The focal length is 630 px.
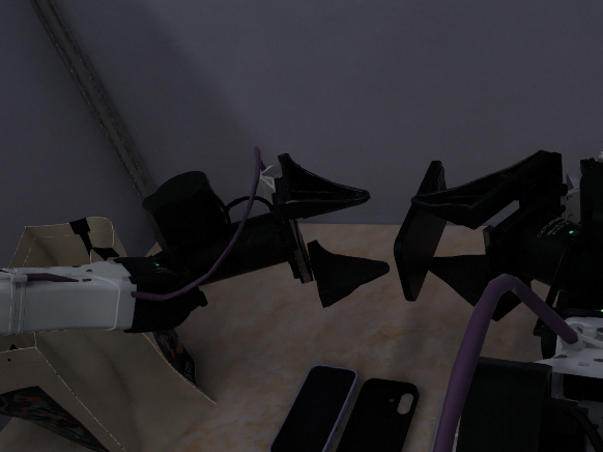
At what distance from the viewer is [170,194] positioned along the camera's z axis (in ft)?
2.053

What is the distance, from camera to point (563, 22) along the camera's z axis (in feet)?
2.669

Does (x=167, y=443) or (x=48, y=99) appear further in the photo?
(x=48, y=99)

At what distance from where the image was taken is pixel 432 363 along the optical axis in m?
0.832

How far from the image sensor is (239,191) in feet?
4.105

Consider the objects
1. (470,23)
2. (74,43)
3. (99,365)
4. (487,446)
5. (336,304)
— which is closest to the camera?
(487,446)

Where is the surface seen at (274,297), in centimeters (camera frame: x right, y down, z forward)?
(-4.6, 11.8, 103.8)

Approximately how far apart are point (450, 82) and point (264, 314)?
45.7cm

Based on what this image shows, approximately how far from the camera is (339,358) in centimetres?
88.8

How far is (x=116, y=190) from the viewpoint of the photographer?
1.278 metres

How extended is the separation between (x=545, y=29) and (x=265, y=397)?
0.618 meters

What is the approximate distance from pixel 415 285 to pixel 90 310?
30.9 centimetres

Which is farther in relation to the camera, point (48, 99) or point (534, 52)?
point (48, 99)

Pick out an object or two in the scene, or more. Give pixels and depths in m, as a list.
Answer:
- dark flat slab (413, 272): 0.574 m
- black phone case (372, 441): 0.759 m

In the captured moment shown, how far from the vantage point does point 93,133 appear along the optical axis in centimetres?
122.3

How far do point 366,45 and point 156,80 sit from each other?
415mm

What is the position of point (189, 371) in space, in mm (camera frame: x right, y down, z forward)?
(-171, 221, 939)

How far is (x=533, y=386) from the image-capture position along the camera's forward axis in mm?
239
